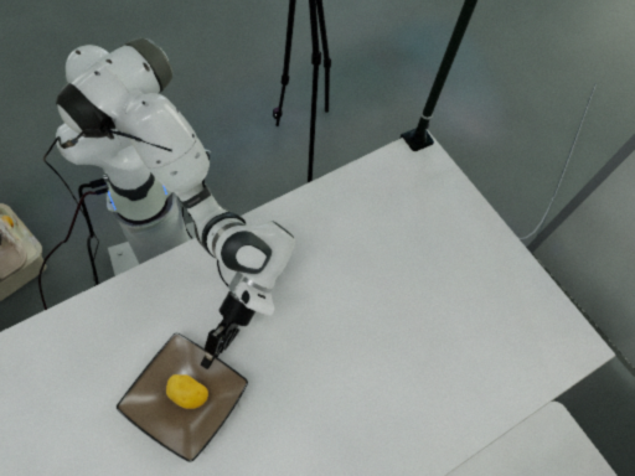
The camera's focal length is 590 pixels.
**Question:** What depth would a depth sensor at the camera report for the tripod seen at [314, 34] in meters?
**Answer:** Approx. 1.86 m.

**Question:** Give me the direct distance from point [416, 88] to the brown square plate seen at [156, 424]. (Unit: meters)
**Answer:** Approx. 2.06 m.

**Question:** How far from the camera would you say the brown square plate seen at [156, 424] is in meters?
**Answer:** Approx. 1.28 m.

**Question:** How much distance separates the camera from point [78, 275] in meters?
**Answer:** Approx. 2.28 m.

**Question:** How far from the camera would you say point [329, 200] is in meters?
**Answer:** Approx. 1.61 m.

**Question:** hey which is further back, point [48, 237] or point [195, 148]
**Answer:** Point [48, 237].

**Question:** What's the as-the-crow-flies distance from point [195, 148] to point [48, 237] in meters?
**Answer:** Approx. 1.51 m.

